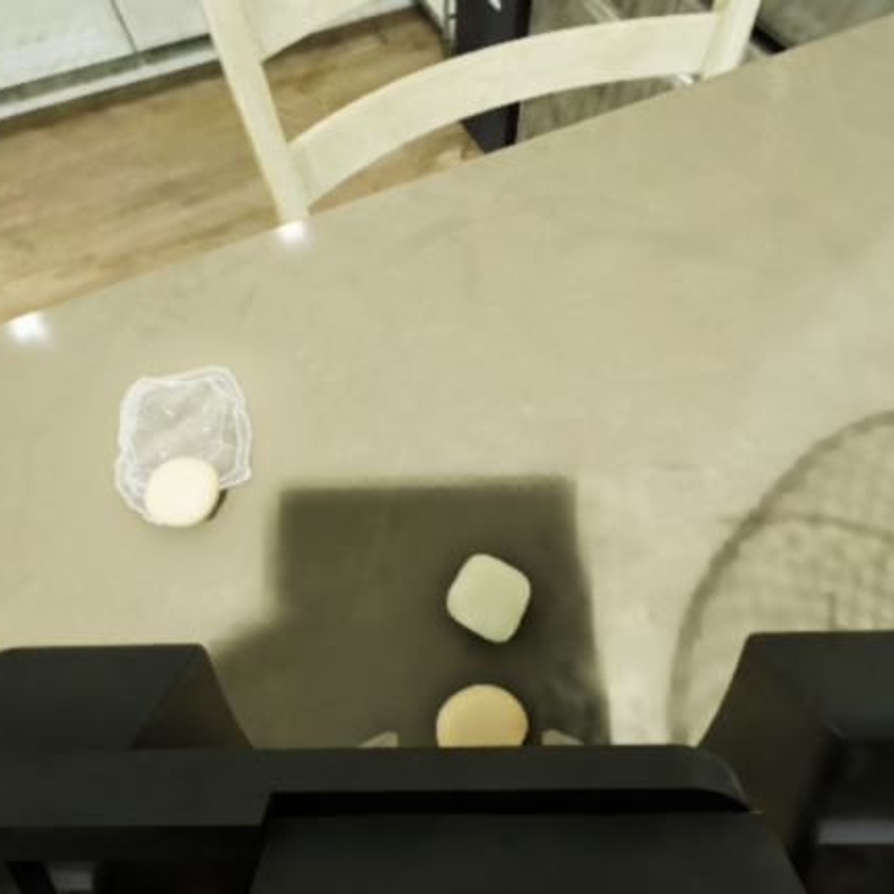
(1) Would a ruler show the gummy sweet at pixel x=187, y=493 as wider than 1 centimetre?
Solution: Yes
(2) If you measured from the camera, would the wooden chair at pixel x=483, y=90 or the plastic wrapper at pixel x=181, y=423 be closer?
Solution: The plastic wrapper
